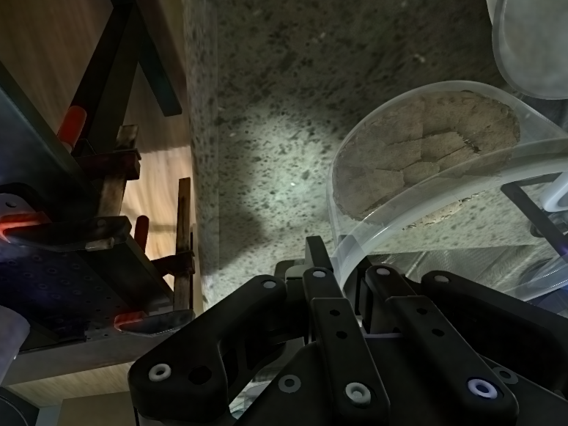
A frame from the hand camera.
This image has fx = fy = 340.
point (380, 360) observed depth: 8.8 cm.
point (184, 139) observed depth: 127.3 cm.
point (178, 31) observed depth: 98.1 cm.
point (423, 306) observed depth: 9.9 cm.
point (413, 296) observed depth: 10.4 cm.
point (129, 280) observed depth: 41.0 cm.
